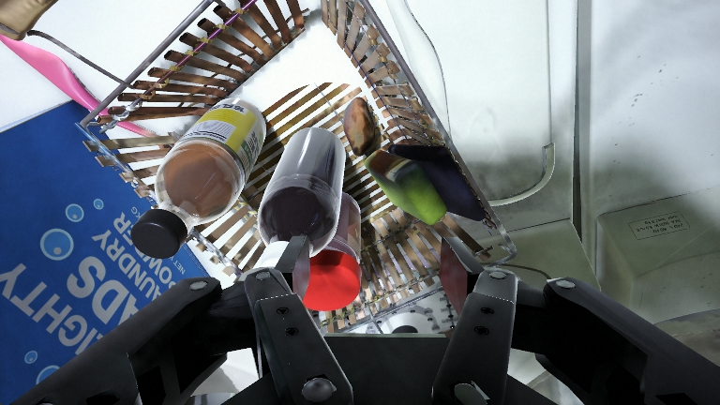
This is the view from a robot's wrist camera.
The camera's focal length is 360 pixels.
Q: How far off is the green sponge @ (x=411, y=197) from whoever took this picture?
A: 33.2 cm
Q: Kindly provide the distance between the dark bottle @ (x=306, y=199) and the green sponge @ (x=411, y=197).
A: 10.9 cm
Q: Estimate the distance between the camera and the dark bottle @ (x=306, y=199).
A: 26.7 cm
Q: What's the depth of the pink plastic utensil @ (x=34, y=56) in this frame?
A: 34.1 cm
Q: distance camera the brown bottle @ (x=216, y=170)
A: 26.3 cm
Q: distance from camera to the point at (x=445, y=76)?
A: 34.2 cm
